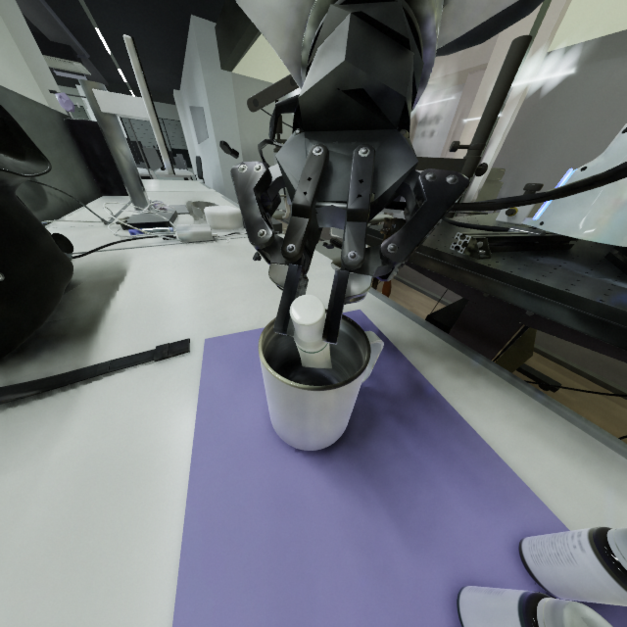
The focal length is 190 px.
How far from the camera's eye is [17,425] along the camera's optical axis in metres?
0.179

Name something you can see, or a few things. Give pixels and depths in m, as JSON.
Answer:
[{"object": "bottle", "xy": [592, 558], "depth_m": 0.096}]

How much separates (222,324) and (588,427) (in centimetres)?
46.5

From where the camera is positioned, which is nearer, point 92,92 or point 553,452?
point 553,452

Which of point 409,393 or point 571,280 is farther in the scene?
point 571,280

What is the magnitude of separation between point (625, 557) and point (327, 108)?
0.262m

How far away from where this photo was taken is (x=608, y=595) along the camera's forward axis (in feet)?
0.305

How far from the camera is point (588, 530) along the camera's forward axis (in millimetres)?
102

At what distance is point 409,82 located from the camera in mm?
101

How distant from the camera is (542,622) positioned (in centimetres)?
7.4

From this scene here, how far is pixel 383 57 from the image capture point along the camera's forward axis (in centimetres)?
9.6

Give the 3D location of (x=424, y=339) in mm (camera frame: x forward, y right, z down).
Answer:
(303, 176, 41)

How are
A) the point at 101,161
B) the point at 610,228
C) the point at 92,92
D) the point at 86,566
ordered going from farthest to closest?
the point at 101,161
the point at 92,92
the point at 610,228
the point at 86,566

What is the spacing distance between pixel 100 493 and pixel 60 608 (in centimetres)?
5.2

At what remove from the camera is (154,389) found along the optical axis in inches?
8.45

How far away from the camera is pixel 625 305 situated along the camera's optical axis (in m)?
0.225

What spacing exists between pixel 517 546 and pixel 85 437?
1.168 ft

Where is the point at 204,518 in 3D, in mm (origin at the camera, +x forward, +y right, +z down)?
(136, -78, 146)
